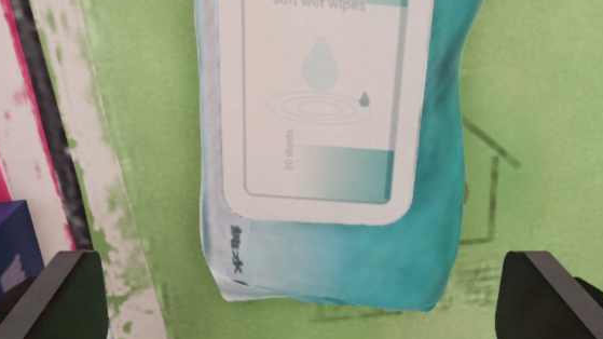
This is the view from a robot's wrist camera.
additional distance pixel [210, 281] beyond pixel [21, 111] (centimeters) = 3
Euclidean pixel [289, 186]–the teal wet wipes pack near [370, 217] (centimeters) = 3
more distant: pixel [353, 14] or the teal wet wipes pack near [370, 217] = teal wet wipes pack near [370, 217]
pixel [127, 240] minus pixel [306, 136] depth (centimeters) = 6
